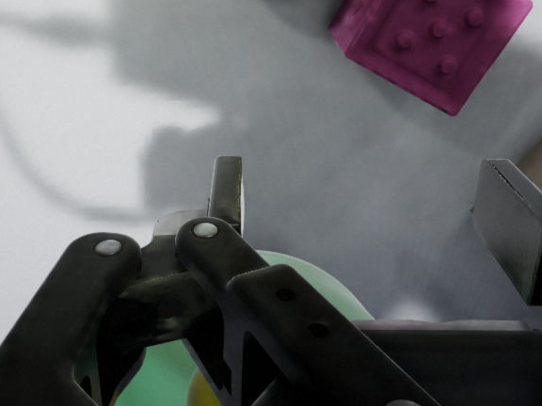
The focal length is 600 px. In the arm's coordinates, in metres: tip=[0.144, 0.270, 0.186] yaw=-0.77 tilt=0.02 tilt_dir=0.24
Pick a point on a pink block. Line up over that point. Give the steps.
Pink block: at (469, 17)
Where the gripper would land: (305, 73)
Offset right in the picture ≈ 0.055 m
Offset up in the picture ≈ 0.037 m
Picture right, in the arm's axes = (cos(yaw), sin(yaw)) = (cos(-0.77), sin(-0.77)) = (0.718, -0.696)
Picture up, in the arm's axes = (-sin(yaw), cos(yaw)) = (0.696, 0.718)
Move = offset right × picture right + offset up × picture up = 0.055 × (0.718, -0.696) + 0.037 × (0.696, 0.718) = (0.065, -0.012) m
New position = tip + move = (0.144, 0.270) + (0.065, -0.012) = (0.209, 0.258) m
Distance to move = √(0.065² + (-0.012)²) = 0.066 m
Already lined up (within 0.02 m)? 0.066 ≥ 0.02, so no
